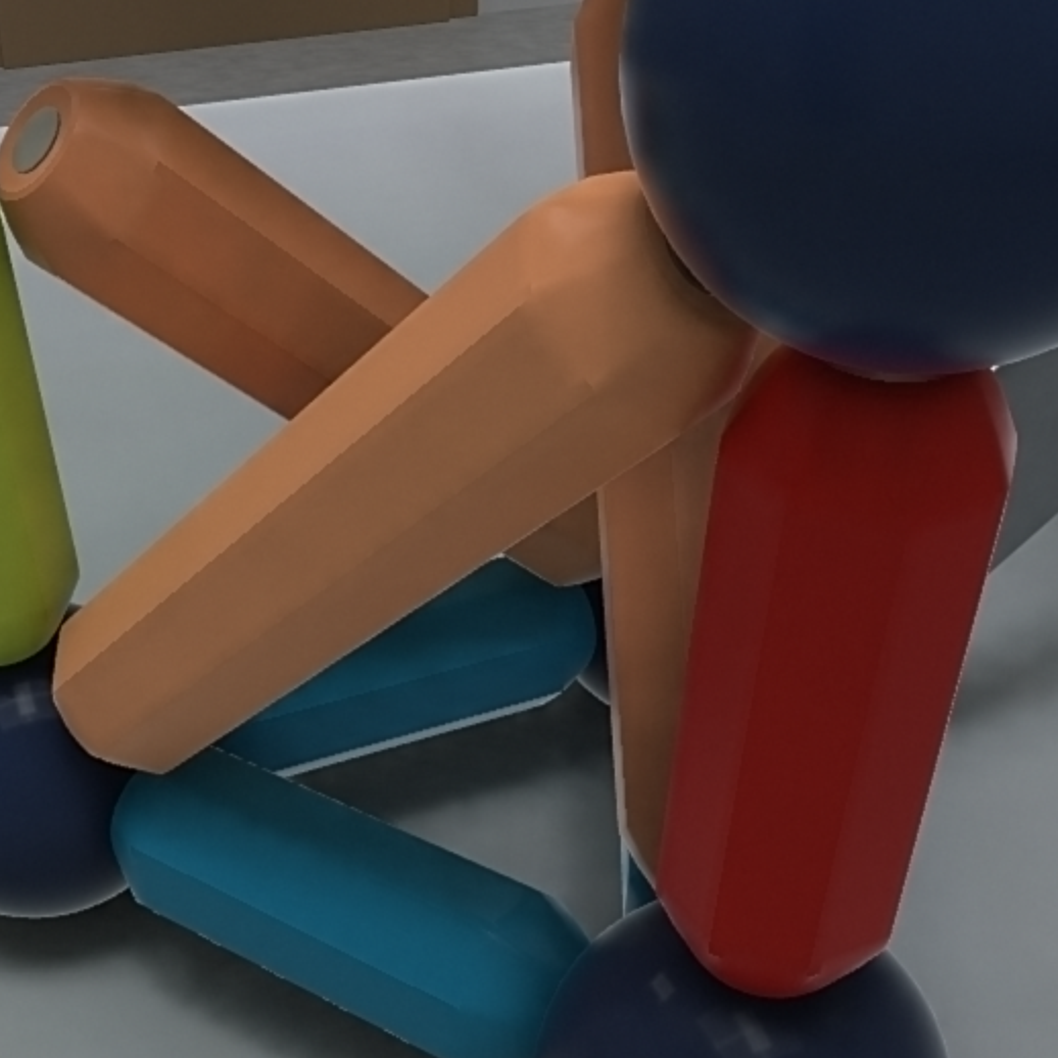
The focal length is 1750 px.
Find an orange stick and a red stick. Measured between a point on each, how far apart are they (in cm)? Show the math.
Orange stick: pixel (209, 276), depth: about 14.8 cm
Red stick: pixel (766, 869), depth: about 12.0 cm
Gap in the image plane: about 6.2 cm
Depth gap = 14.8 - 12.0 = 2.8 cm
Distance = sqrt(gap in the image plane^2 + depth gap^2) = sqrt(6.2^2 + 2.8^2) = 6.8 cm
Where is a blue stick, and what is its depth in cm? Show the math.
Pixel: (315, 926)
Opposite edges: (301, 986), (378, 819)
Span in the image = sqrt((378 - 301)^2 + (986 - 819)^2) = 184 px
Actual span: about 1.7 cm
Depth = focal length * actual span / span in the image = 1750 * 1.7 / 184 = 16.2 cm
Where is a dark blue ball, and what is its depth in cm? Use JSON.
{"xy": [1040, 131], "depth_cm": 7.9}
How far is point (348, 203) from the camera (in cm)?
38.4
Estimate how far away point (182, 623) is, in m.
0.145
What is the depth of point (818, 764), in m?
0.113
